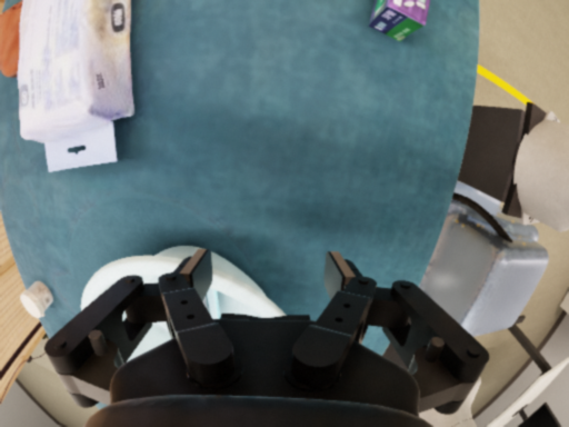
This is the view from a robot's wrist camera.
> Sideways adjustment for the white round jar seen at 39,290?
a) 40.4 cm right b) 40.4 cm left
b
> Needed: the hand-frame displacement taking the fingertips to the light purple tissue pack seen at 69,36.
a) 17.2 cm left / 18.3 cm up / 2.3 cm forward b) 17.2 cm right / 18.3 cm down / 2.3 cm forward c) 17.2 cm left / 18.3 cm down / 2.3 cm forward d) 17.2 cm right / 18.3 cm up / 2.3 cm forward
a
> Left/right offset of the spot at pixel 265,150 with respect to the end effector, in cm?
0.5 cm left
